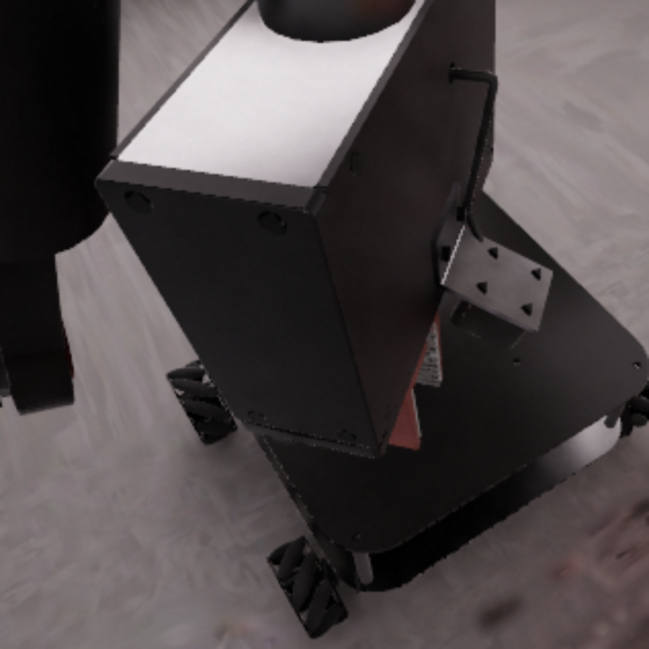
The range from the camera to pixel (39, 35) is 0.14 m.
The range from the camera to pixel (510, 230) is 1.10 m.
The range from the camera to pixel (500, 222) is 1.12 m.
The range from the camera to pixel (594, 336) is 0.94 m.
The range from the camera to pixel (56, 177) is 0.17 m.
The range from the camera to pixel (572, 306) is 0.98 m.
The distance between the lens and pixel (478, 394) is 0.90 m.
